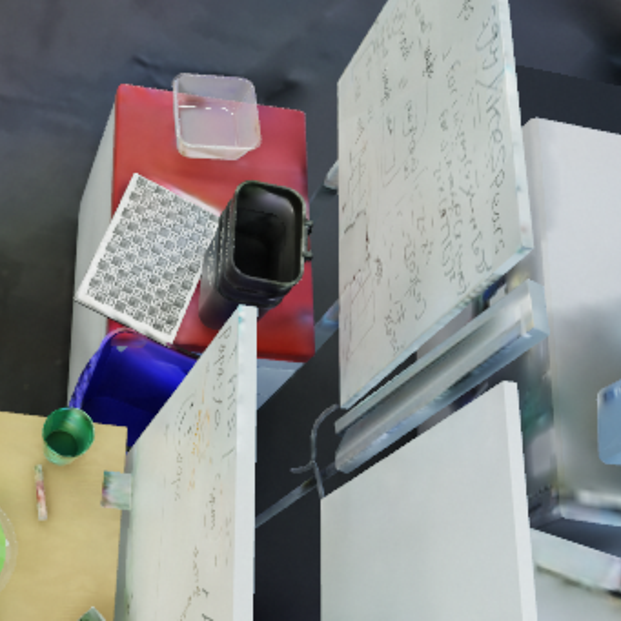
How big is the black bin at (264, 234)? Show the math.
Actual size ≈ 19.5 cm
Edges: (266, 293), (274, 184)
Size in pixels = √((274 - 266)² + (293 - 184)²) = 109 px
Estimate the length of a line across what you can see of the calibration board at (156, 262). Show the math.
Actual size ≈ 19.3 cm
Edges: (104, 236), (196, 282)
Size in pixels = √((196 - 104)² + (282 - 236)²) = 103 px
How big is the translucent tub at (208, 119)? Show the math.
Actual size ≈ 16.9 cm
Edges: (174, 116), (258, 116)
Size in pixels = 258 - 174 = 84 px
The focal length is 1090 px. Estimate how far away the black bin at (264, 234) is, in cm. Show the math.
Distance = focal length · actual size / size in pixels = 1090 · 19.5 / 109 = 195.0 cm
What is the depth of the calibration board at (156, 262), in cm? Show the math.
Distance = focal length · actual size / size in pixels = 1090 · 19.3 / 103 = 204.2 cm
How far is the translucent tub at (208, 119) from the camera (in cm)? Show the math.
Distance = focal length · actual size / size in pixels = 1090 · 16.9 / 84 = 219.3 cm
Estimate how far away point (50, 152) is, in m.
2.738
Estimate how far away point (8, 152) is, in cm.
271.0
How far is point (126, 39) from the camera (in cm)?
293.5
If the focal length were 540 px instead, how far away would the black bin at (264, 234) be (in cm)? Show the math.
Distance = focal length · actual size / size in pixels = 540 · 19.5 / 109 = 96.6 cm
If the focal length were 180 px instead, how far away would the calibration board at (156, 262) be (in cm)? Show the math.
Distance = focal length · actual size / size in pixels = 180 · 19.3 / 103 = 33.7 cm
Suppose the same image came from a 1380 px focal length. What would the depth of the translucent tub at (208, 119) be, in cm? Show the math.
Distance = focal length · actual size / size in pixels = 1380 · 16.9 / 84 = 277.6 cm
